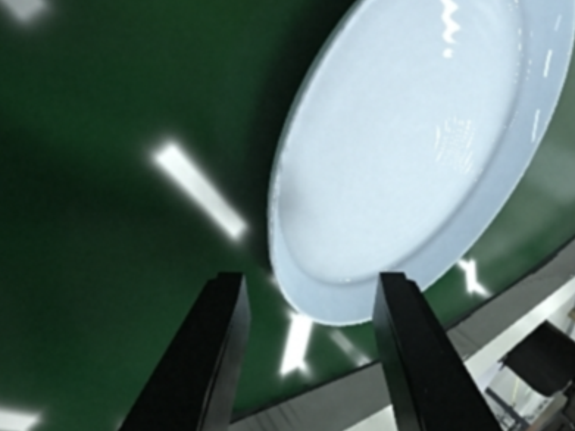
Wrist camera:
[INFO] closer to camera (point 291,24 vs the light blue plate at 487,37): Point 291,24
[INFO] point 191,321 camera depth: 3.8 inches
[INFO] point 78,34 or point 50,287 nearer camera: Point 78,34
